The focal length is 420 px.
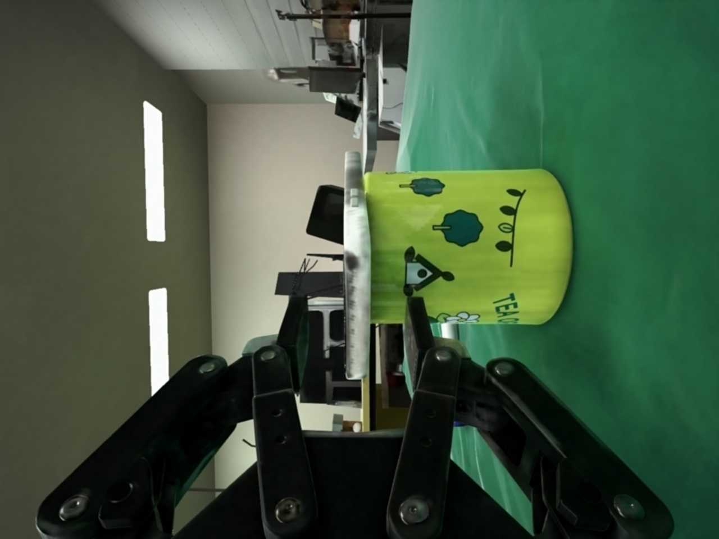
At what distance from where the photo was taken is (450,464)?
0.104 m

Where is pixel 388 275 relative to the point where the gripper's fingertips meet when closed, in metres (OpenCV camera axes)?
(0.015, -0.016, 0.011)

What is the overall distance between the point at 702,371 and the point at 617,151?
8.5 cm

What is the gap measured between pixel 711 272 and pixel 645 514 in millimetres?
67

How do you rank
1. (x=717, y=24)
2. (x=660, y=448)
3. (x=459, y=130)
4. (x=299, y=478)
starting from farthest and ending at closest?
(x=459, y=130) > (x=660, y=448) > (x=717, y=24) > (x=299, y=478)

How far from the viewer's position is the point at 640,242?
148 mm

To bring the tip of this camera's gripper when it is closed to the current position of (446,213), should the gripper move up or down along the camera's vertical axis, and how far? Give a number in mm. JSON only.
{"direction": "up", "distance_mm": 45}

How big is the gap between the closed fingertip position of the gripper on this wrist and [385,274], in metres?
0.024

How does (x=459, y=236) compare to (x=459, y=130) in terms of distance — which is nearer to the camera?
(x=459, y=236)

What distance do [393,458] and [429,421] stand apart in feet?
0.042

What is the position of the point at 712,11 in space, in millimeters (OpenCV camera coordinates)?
(96, -70, 114)

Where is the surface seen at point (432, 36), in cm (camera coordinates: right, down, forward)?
(9.3, -29.9, 53.6)

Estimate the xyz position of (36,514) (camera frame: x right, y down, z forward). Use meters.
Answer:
(-0.069, 0.052, 0.090)

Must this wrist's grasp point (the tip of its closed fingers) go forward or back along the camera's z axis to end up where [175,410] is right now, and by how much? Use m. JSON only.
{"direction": "back", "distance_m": 0.068}

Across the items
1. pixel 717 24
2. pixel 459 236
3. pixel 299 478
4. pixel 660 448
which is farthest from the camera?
pixel 459 236

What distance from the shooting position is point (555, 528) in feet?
0.314

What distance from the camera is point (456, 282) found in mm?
197

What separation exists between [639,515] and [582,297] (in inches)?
4.41

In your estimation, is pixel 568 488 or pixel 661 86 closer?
pixel 568 488

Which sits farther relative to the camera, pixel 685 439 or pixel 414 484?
pixel 685 439

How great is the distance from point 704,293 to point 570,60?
12.5 cm

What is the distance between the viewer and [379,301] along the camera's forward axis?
20.2 centimetres

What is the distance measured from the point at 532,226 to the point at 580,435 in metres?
0.108

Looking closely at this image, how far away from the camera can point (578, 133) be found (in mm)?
186

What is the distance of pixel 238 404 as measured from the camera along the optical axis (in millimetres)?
134

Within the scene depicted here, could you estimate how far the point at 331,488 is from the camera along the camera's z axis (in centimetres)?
9.7

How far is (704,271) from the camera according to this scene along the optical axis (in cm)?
11.7
